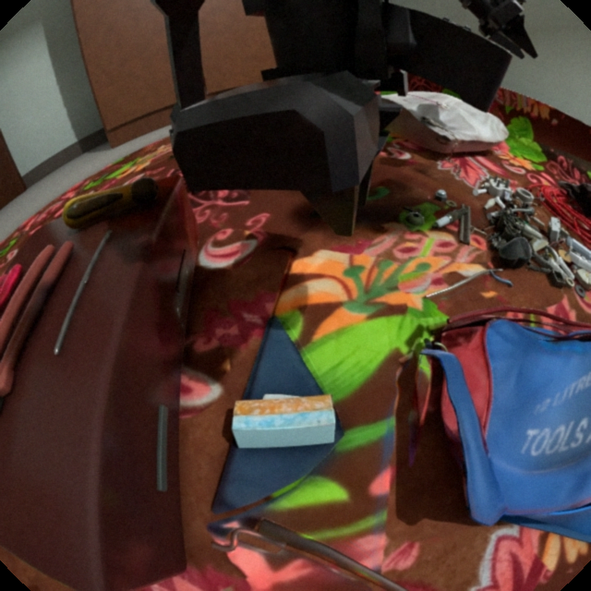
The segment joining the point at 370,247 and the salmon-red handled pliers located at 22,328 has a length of 0.345 metres.
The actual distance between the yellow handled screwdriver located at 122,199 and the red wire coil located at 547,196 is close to 0.707 metres.
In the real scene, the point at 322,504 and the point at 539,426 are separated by 0.162 metres, point to point.
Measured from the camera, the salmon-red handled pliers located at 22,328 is 0.128 metres away.
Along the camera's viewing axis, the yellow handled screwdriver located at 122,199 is 0.222 metres out.
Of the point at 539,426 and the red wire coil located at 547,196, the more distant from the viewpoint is the red wire coil located at 547,196.
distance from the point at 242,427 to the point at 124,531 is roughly 0.095 metres
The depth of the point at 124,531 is 0.078 metres.
